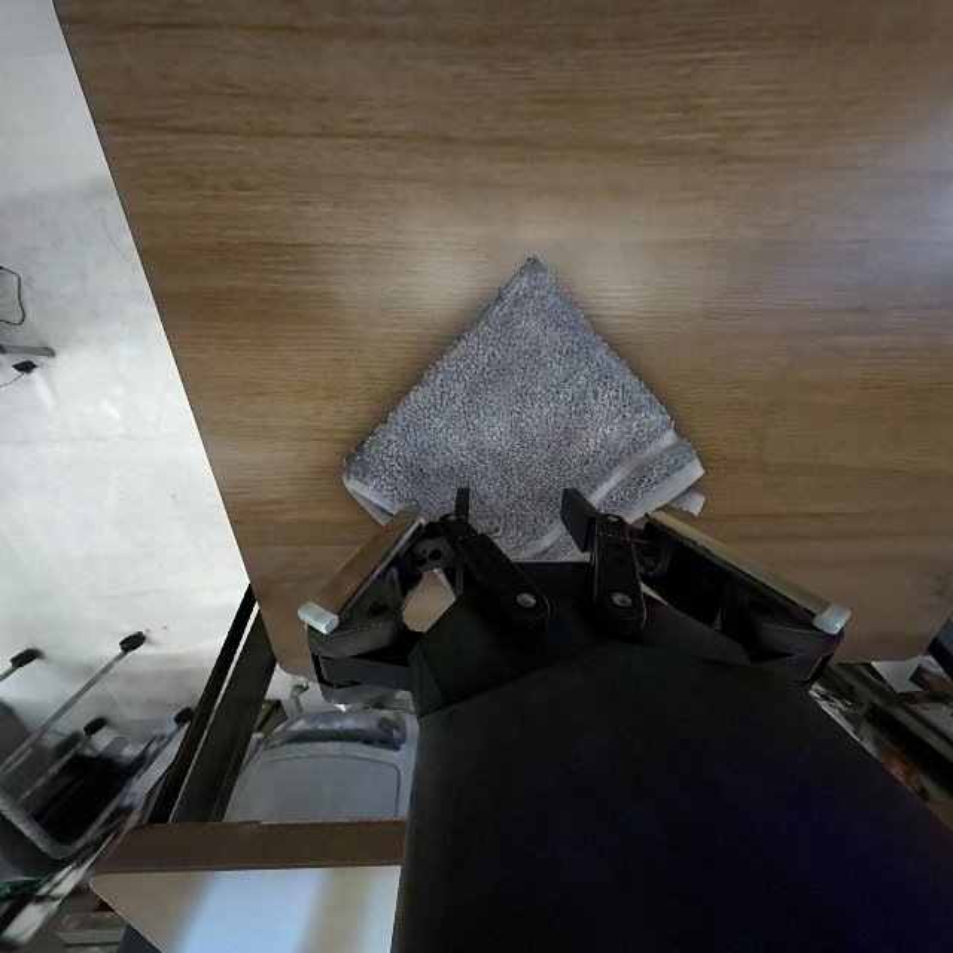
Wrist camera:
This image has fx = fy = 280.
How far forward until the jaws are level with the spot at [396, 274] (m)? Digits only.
0.040
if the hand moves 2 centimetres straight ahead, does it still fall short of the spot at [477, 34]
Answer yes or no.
Yes
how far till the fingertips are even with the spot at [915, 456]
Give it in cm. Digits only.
3.8
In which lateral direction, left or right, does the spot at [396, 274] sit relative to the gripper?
left
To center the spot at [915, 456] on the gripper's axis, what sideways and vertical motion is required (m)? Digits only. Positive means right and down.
(0.302, -0.016)
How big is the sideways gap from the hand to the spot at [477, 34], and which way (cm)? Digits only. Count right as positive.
-2.3
